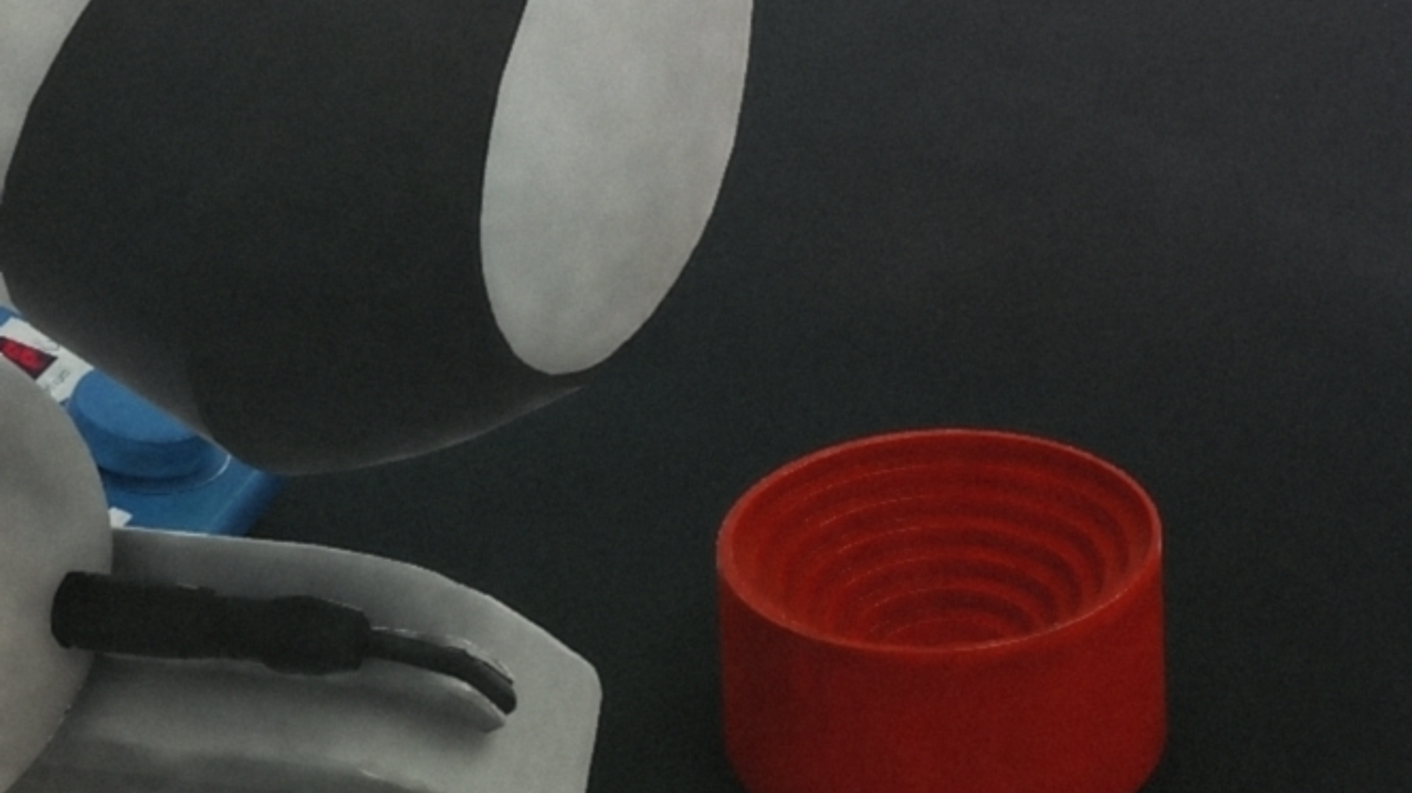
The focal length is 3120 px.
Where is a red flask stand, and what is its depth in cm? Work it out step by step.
Location: (926, 721)
Edges: (721, 651), (1162, 637)
Apparent size = sqrt((1162 - 721)**2 + (651 - 637)**2) = 441 px
True size ~ 9.3 cm
Distance from the camera = focal length * true size / apparent size = 3120 * 9.3 / 441 = 65.8 cm
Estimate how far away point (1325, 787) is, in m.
0.667
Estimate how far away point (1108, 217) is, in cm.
92.9
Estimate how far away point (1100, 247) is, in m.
0.911
